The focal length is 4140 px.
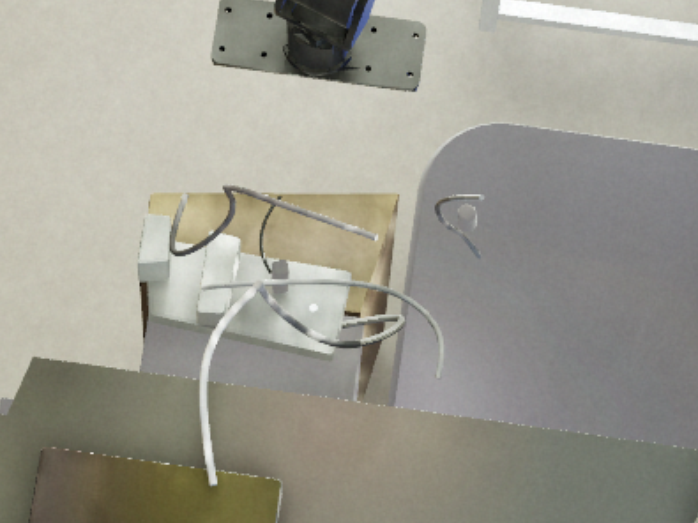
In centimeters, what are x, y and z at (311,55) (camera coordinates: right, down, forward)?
(-3.5, -19.3, 388.4)

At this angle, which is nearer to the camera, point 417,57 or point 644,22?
point 417,57

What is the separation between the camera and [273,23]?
154.92 inches

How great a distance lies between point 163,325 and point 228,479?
36.3cm

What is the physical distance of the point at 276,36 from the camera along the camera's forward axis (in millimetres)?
3931

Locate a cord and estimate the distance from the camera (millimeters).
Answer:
[278,308], 3959 millimeters

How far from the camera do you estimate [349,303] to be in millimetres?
4146

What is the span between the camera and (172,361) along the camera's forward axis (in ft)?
13.522

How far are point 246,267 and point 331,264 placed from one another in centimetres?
9.0

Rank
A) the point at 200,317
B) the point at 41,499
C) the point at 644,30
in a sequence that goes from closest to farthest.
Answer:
the point at 41,499, the point at 200,317, the point at 644,30

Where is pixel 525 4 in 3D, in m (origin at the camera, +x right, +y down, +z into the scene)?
(0.201, -0.292, 4.701)

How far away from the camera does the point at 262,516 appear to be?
379.5cm

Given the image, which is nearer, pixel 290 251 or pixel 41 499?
pixel 41 499

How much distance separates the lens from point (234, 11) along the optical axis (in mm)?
3938

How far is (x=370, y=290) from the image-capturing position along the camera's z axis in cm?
418.5

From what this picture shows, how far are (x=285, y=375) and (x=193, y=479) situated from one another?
1.104 feet

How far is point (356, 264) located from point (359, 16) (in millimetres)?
406

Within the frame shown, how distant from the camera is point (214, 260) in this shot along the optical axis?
4.085 m
